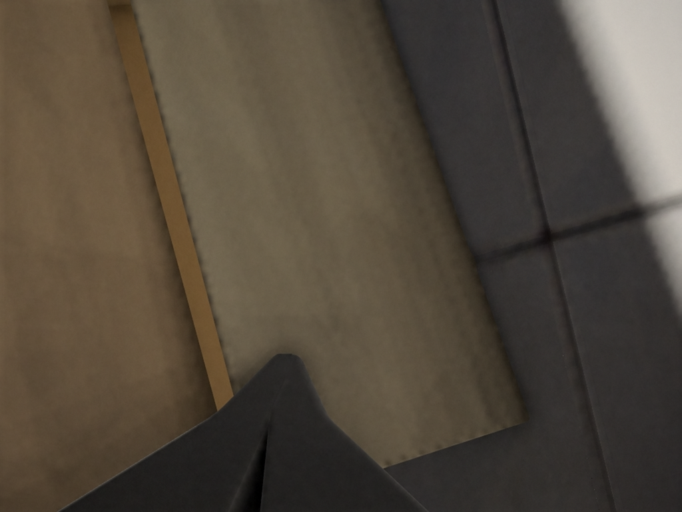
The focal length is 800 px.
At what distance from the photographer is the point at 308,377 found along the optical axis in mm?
124

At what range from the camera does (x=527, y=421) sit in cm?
16.9

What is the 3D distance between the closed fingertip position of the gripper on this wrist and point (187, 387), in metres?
0.021

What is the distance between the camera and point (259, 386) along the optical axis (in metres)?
0.117

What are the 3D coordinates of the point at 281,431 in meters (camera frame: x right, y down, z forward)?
(-0.007, 0.021, 0.098)

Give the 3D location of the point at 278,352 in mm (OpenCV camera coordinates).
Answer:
(-12, 18, 150)

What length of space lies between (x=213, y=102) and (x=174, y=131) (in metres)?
0.012

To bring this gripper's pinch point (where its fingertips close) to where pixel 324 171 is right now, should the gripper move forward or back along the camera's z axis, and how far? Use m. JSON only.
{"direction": "forward", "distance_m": 0.029}

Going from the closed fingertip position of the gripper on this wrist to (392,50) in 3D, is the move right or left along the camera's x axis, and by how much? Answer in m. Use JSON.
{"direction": "right", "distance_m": 0.022}

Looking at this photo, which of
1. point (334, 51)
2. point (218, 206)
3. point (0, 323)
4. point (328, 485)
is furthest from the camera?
point (334, 51)

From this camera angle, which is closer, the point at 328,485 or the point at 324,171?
the point at 328,485

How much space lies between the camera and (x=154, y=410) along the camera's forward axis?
145 millimetres

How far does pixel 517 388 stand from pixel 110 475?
84 millimetres

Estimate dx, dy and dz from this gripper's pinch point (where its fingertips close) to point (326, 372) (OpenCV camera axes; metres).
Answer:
(0.007, 0.000, 0.011)

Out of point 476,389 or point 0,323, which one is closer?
point 0,323

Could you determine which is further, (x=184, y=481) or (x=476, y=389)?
(x=476, y=389)

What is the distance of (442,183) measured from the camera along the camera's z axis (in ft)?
0.600

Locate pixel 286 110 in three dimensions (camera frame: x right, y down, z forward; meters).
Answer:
(-0.012, -0.031, 0.172)

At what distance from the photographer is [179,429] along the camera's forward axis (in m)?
0.146

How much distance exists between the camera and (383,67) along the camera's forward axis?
18.9 cm

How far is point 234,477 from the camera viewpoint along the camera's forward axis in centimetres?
8.4

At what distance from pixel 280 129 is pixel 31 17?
5.4cm

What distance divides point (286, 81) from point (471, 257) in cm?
5.6

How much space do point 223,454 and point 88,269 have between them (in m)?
0.069

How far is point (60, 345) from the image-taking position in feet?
0.458

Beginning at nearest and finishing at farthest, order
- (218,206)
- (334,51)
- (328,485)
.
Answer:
(328,485) < (218,206) < (334,51)

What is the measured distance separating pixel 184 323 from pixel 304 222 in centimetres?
3.1
